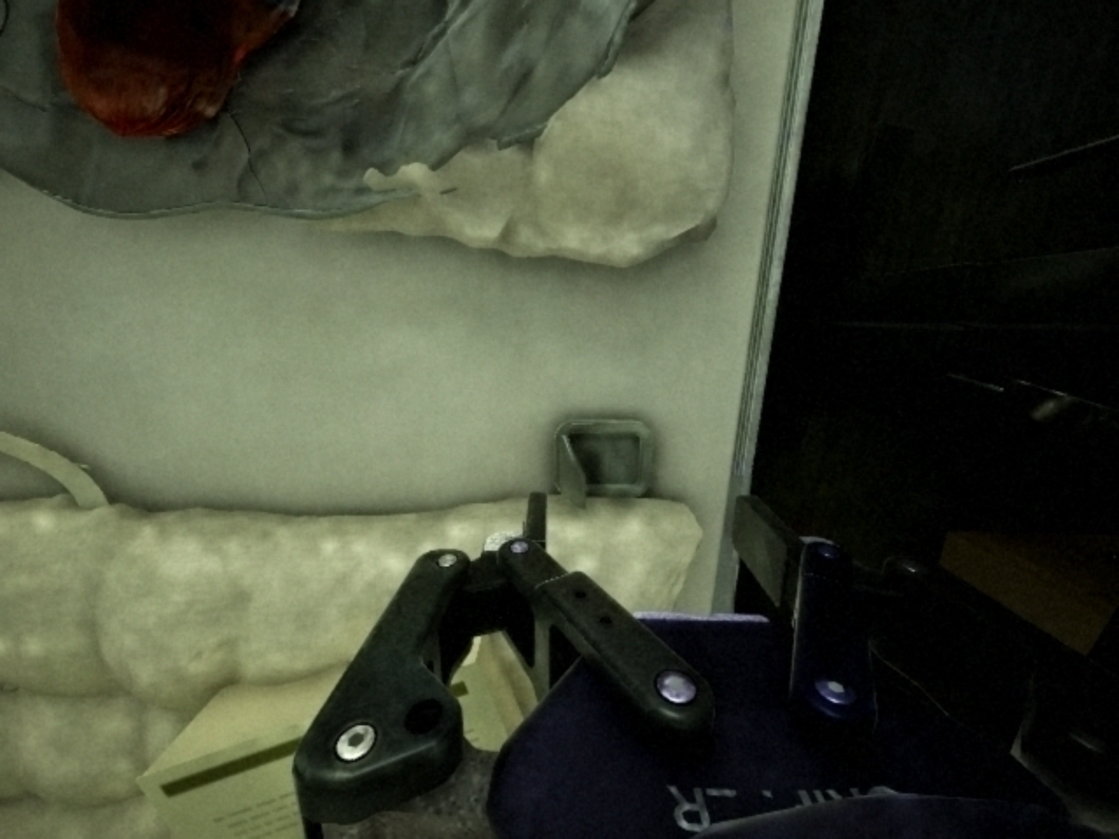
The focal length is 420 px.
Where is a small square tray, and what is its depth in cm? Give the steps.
Pixel: (600, 467)
Endpoints: (554, 464), (652, 464)
Apparent size = 652 − 554 = 98 px
Actual size ≈ 5.2 cm
Distance from the camera = focal length × actual size / apparent size = 420 × 5.2 / 98 = 22.3 cm
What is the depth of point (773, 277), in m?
0.405
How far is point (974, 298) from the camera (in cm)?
53.8
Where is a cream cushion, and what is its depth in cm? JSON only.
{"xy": [537, 200], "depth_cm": 16.3}
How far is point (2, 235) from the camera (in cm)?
21.0
